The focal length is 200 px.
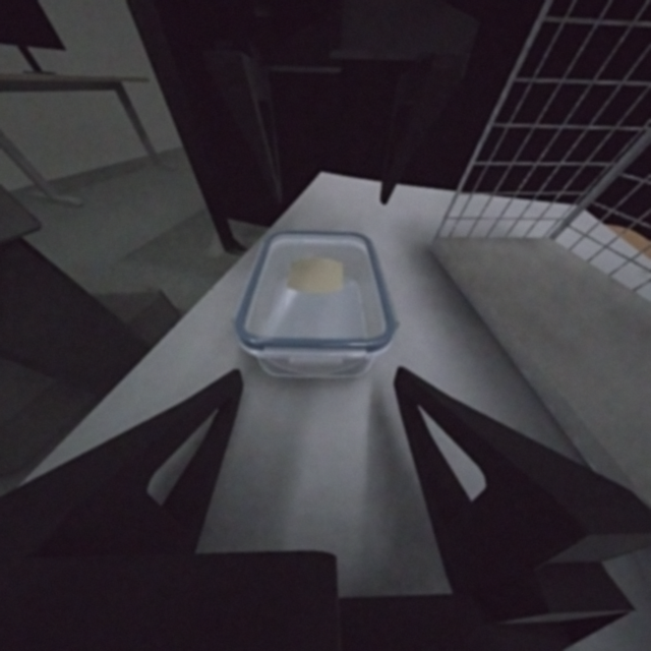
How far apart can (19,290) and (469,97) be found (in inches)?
51.40

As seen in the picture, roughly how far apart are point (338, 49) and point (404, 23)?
0.032m

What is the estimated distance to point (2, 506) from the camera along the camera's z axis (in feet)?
0.127

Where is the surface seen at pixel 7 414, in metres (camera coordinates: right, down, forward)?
(-0.594, 0.166, 0.367)

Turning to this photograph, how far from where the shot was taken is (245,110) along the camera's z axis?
11.4 cm

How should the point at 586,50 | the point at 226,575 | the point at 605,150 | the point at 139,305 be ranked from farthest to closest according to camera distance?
the point at 605,150 > the point at 586,50 > the point at 139,305 > the point at 226,575

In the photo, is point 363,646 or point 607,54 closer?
point 363,646

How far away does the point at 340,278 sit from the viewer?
0.130 metres

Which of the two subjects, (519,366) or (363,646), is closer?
(363,646)

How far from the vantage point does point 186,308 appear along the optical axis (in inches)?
40.84

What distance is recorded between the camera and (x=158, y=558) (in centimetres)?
3.3

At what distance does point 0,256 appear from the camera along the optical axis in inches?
9.35

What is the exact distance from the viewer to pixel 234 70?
0.329 feet

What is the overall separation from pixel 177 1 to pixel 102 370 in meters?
1.377

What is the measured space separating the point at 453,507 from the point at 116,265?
1.864 m

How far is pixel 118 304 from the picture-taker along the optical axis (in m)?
0.502

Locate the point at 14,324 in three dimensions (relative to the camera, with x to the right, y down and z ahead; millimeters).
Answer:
(-410, -1, 259)
